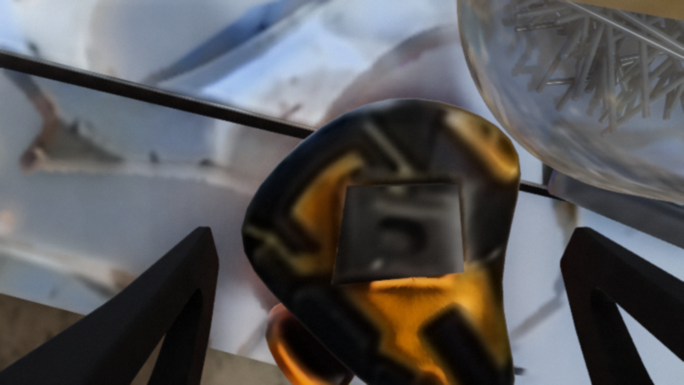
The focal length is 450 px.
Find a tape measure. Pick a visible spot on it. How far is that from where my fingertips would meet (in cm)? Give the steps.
Where the fingertips would meet: at (391, 243), depth ~ 11.5 cm
Tape measure: at (403, 230), depth ~ 10.8 cm
Ahead = object depth - fingertip depth = 10.8 - 11.5 = -0.7 cm
Right of the fingertips ~ 0.2 cm
Down from the fingertips ~ -0.4 cm
Distance = sqrt(ahead**2 + right**2 + down**2) = sqrt((-0.7)**2 + 0.2**2 + (-0.4)**2) = 0.8 cm
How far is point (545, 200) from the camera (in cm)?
14.7
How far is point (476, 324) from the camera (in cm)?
11.5
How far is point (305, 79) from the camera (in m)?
0.137
